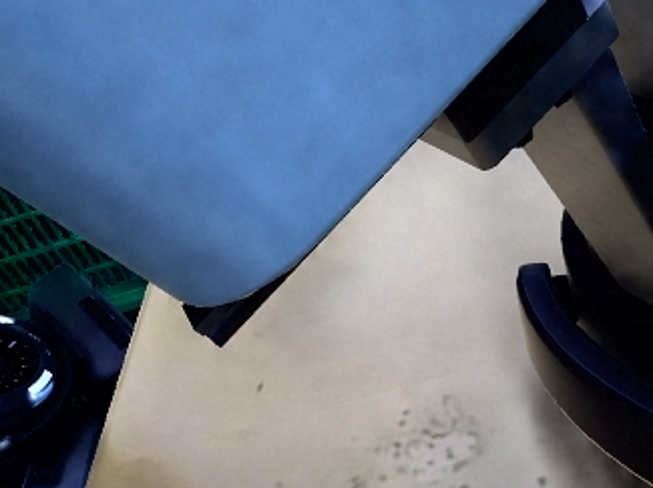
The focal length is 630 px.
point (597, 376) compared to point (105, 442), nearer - point (597, 376)
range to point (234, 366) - 33 cm
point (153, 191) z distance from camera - 7 cm
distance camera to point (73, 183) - 7 cm
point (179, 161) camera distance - 7 cm
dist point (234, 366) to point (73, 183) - 27 cm
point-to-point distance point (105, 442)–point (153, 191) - 28 cm
